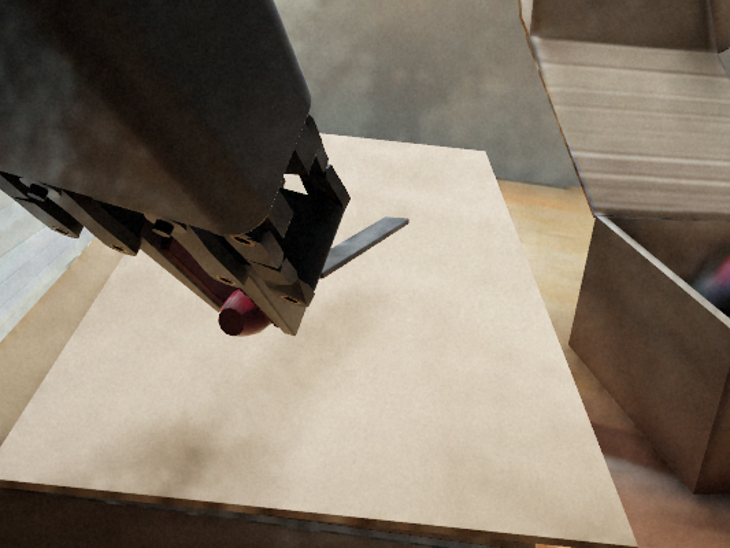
Measured from the camera, the surface at (110,333) is 0.399 meters away.
The z-distance from the camera to the surface at (456,213) is 0.592 meters.
Going straight from the surface at (723,541) to the surface at (296,10) covers 0.739 meters.
Looking through the camera, the surface at (275,17) is about 0.185 meters away.
The distance between the lens and the surface at (604,39) is 0.721 meters.
The distance separating the surface at (456,213) and the surface at (110,333) is roughly 0.256 meters.
Checking the surface at (359,532) against the surface at (296,10), the one with less depth is the surface at (359,532).
